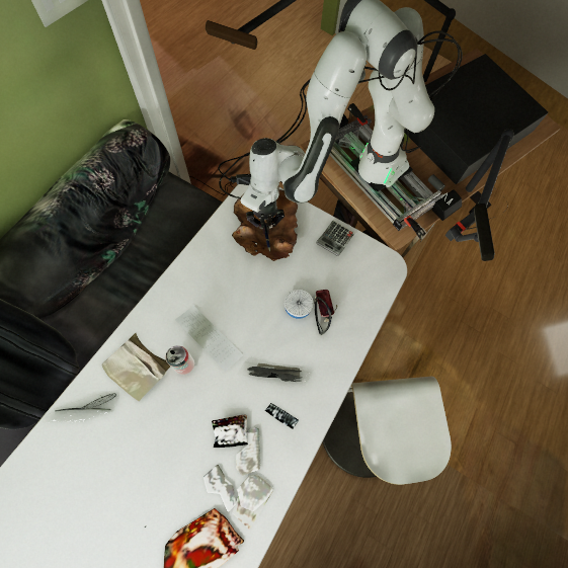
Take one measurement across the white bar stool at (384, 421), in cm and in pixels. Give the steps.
Actual size ≈ 37.9 cm
Edges: (381, 380), (390, 482)
Size in the image = √((390 - 381)² + (482 - 380)²) = 102 px
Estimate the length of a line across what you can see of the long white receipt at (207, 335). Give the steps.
Actual size ≈ 24.6 cm
Edges: (184, 312), (234, 363)
Size in the image = √((234 - 184)² + (363 - 312)²) = 71 px
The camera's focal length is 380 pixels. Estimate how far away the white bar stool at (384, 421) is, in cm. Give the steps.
Depth = focal length × actual size / size in the image = 380 × 37.9 / 102 = 141.2 cm
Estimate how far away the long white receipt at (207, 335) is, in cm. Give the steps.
Depth = focal length × actual size / size in the image = 380 × 24.6 / 71 = 131.7 cm
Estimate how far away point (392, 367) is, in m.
2.12
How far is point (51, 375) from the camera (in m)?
1.19
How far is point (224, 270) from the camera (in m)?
1.35
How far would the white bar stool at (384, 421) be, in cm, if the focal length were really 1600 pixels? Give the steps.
Depth = focal length × actual size / size in the image = 1600 × 37.9 / 102 = 594.5 cm
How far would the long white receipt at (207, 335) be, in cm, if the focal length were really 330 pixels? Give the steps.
Depth = focal length × actual size / size in the image = 330 × 24.6 / 71 = 114.3 cm
